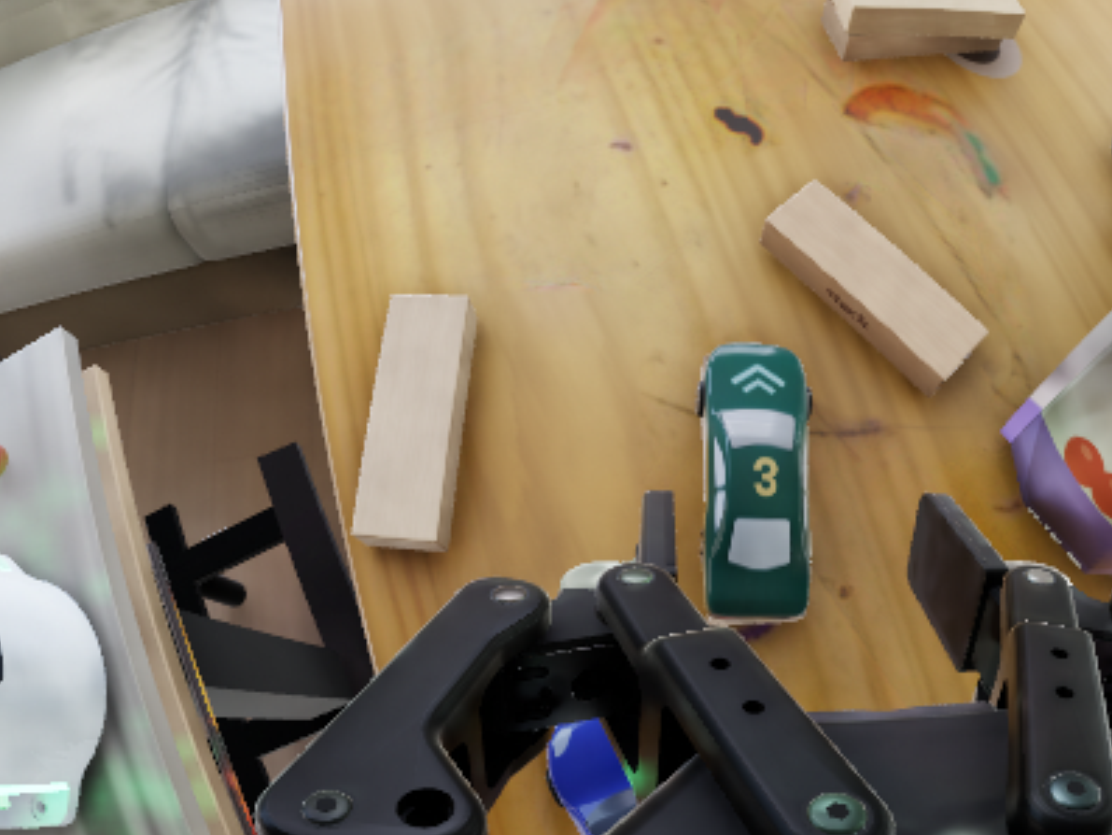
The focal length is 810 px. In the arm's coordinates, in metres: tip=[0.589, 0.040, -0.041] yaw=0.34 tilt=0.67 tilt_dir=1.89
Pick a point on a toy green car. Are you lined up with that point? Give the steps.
Toy green car: at (766, 438)
Where the gripper would land if lowered straight down: (775, 550)
Gap right in the picture: about -0.003 m
Gap up in the picture: about 0.029 m
Picture right, in the arm's axes = (cos(yaw), sin(yaw)) = (cos(0.34), sin(0.34)) = (0.943, 0.333)
Picture up, in the arm's axes = (-sin(yaw), cos(yaw)) = (-0.333, 0.943)
Move = gap right * picture right + gap up * picture up = -0.003 * (0.943, 0.333) + 0.029 * (-0.333, 0.943) = (-0.012, 0.026) m
New position = tip + move = (0.589, 0.040) + (-0.012, 0.026) = (0.577, 0.066) m
Distance to move = sqrt((-0.012)^2 + 0.026^2) = 0.029 m
Lined up (within 0.02 m)? 0.029 >= 0.02, so no
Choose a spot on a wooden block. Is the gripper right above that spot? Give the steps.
Wooden block: at (889, 49)
Where the gripper would land if lowered straight down: (775, 550)
Gap right in the picture: about 0.061 m
Gap up in the picture: about 0.202 m
Picture right, in the arm's axes = (cos(yaw), sin(yaw)) = (cos(0.34), sin(0.34)) = (0.943, 0.333)
Picture up, in the arm's axes = (-sin(yaw), cos(yaw)) = (-0.333, 0.943)
Move = gap right * picture right + gap up * picture up = 0.061 * (0.943, 0.333) + 0.202 * (-0.333, 0.943) = (-0.010, 0.211) m
New position = tip + move = (0.589, 0.040) + (-0.010, 0.211) = (0.579, 0.251) m
Distance to move = sqrt((-0.010)^2 + 0.211^2) = 0.211 m
Lined up (within 0.02 m)? 0.211 >= 0.02, so no
